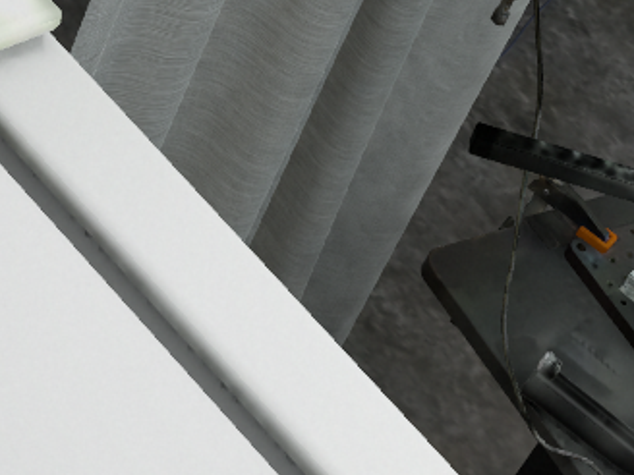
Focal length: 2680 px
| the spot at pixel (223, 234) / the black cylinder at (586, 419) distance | 1.3 m |
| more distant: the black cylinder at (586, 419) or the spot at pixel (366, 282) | the spot at pixel (366, 282) |
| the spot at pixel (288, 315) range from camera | 1.3 m |
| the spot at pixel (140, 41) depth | 2.4 m |
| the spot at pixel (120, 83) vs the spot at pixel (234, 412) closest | the spot at pixel (234, 412) |
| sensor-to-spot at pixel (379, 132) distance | 3.1 m |
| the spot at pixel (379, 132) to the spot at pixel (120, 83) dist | 0.7 m |
